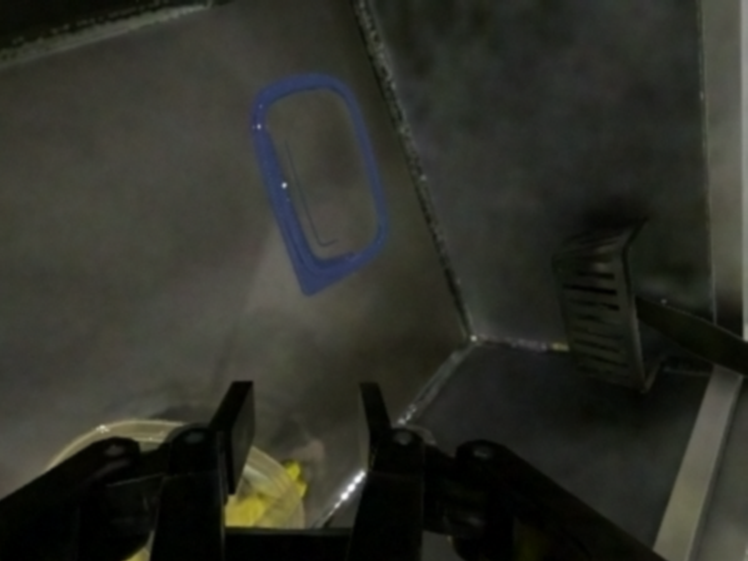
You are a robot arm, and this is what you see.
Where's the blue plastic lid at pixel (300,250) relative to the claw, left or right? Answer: The blue plastic lid? left.
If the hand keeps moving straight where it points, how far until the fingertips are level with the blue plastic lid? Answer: It's 202 mm.
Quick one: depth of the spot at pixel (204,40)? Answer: It's 288 mm away.
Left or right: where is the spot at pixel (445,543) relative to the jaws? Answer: I'm going with right.
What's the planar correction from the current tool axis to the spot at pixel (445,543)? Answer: Move the gripper 100 mm right and 175 mm down.
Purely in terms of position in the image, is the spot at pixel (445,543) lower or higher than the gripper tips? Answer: In the image, the spot at pixel (445,543) appears lower than the gripper tips.
